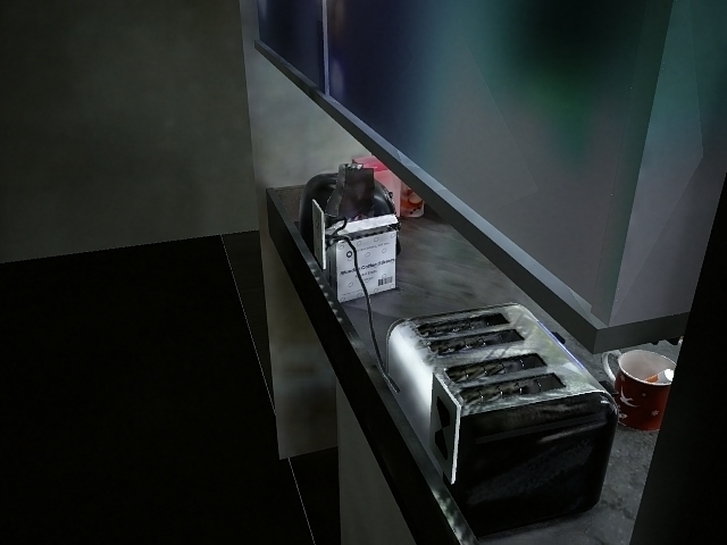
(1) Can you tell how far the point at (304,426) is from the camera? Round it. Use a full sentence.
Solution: The point at (304,426) appears at a camera distance of 214 centimetres.
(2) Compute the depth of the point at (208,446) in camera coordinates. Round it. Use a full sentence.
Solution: From the viewpoint of this photo, the point at (208,446) is 223 centimetres away.
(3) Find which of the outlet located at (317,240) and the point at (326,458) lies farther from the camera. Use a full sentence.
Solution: Depth comparison of the outlet located at (317,240) and the point at (326,458): the farther is the point at (326,458).
